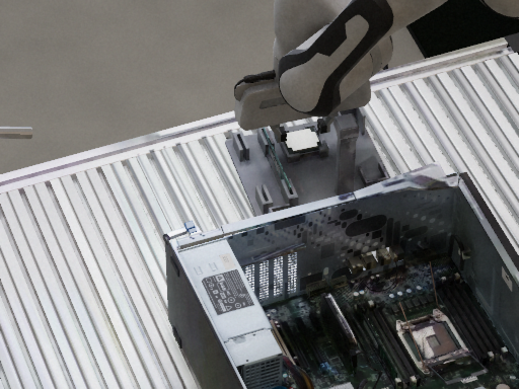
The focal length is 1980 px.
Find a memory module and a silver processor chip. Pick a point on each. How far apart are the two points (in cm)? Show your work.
Memory module: pixel (275, 160), depth ≈ 291.0 cm
Silver processor chip: pixel (311, 142), depth ≈ 295.1 cm
Difference in the image plane ≈ 6.1 cm
Depth difference = 295.1 - 291.0 = 4.1 cm
Straight-line distance = √(difference in the image plane² + depth difference²) = √(6.1² + 4.1²) = 7.3 cm
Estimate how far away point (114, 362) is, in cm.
267.1
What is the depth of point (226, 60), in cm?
435.8
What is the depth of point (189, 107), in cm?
424.7
